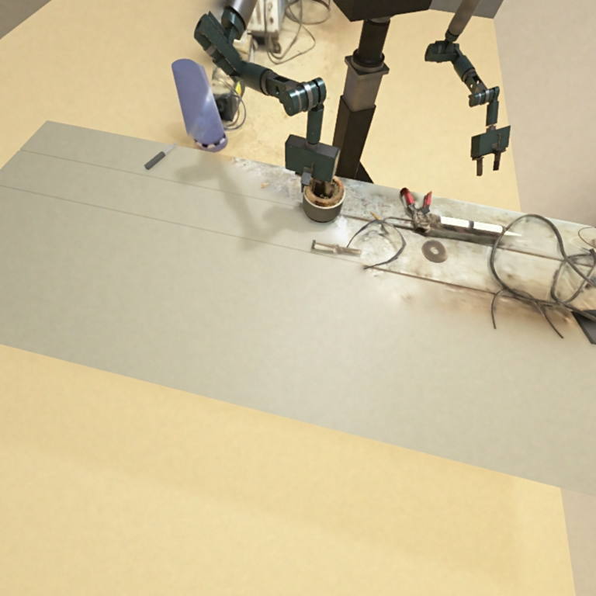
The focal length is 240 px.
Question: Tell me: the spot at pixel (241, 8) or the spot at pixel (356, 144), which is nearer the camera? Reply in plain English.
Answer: The spot at pixel (241, 8) is in front.

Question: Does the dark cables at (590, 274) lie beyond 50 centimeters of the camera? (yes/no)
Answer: Yes.

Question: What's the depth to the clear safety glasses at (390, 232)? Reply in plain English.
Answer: Its depth is about 80.6 centimeters.

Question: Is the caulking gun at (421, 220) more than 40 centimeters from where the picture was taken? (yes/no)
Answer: Yes.

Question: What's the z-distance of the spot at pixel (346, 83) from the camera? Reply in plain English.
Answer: It's roughly 107.7 centimeters from the lens.

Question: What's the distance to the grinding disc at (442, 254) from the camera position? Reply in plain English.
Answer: That's 80.8 centimeters.

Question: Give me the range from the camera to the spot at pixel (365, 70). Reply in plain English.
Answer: Close to 97.1 centimeters.

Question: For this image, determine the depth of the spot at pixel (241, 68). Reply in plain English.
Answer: Around 65.8 centimeters.

